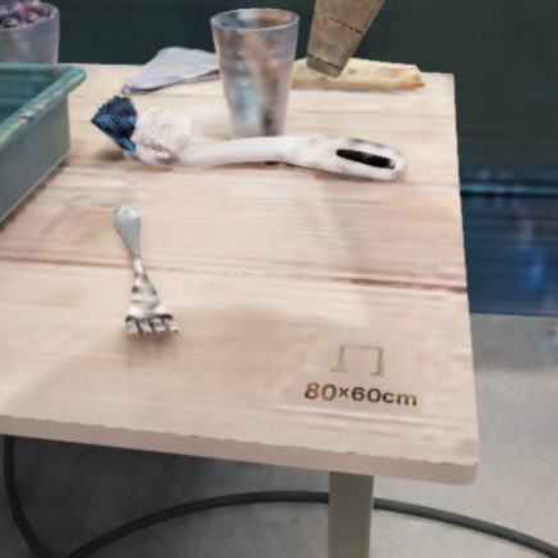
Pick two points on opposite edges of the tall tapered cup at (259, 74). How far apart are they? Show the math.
True span ≈ 6.0 cm
Edges: (219, 74), (291, 74)
Apparent span = 291 - 219 = 72 px
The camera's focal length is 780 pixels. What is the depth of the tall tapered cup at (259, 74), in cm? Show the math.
Depth = focal length × true span / apparent span = 780 × 6.0 / 72 = 65.0 cm
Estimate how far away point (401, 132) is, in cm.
70.5
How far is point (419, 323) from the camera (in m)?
0.45
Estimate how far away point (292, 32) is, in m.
0.63
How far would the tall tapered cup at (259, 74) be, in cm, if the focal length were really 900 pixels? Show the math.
Depth = focal length × true span / apparent span = 900 × 6.0 / 72 = 75.0 cm
